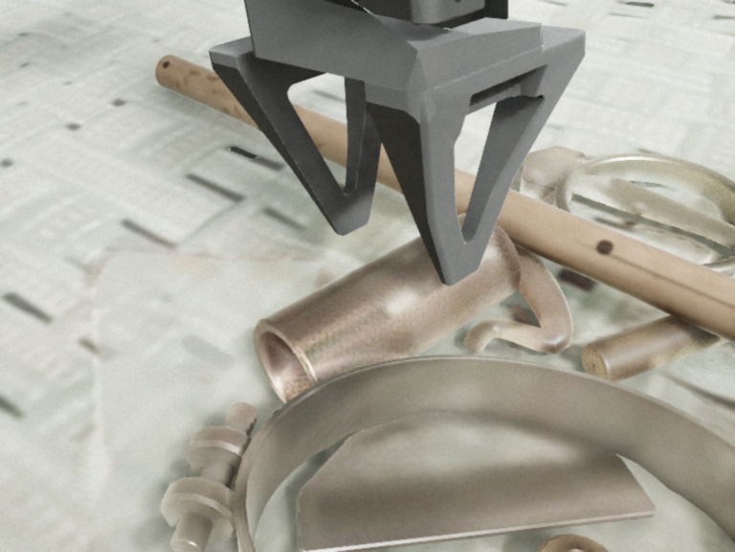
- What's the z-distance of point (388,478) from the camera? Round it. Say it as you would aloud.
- eight inches
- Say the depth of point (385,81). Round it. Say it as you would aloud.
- six inches
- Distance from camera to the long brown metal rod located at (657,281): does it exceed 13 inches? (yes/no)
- no
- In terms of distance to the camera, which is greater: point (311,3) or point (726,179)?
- point (726,179)
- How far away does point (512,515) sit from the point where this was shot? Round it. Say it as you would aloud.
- eight inches
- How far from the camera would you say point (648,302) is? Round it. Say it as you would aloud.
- ten inches
